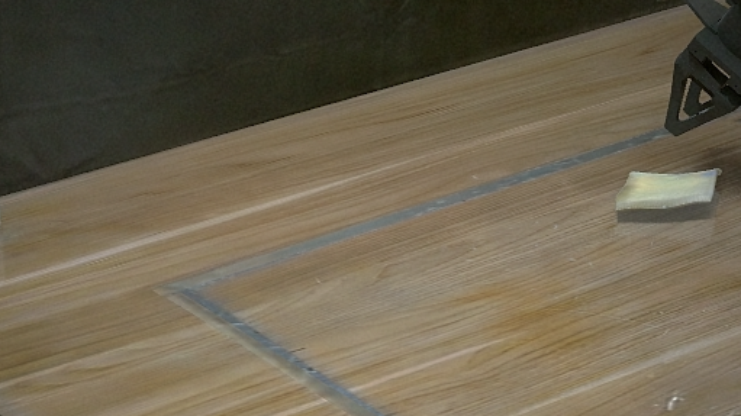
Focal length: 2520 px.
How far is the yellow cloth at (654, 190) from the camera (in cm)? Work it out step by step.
Physical size ≈ 8.5 cm
Edges: (617, 192), (714, 187)
Apparent size = √((714 − 617)² + (192 − 187)²) = 97 px
Distance = focal length × physical size ÷ apparent size = 2520 × 8.5 ÷ 97 = 220.8 cm
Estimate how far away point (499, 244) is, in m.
2.146
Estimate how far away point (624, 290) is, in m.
2.053
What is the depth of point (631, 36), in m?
2.607
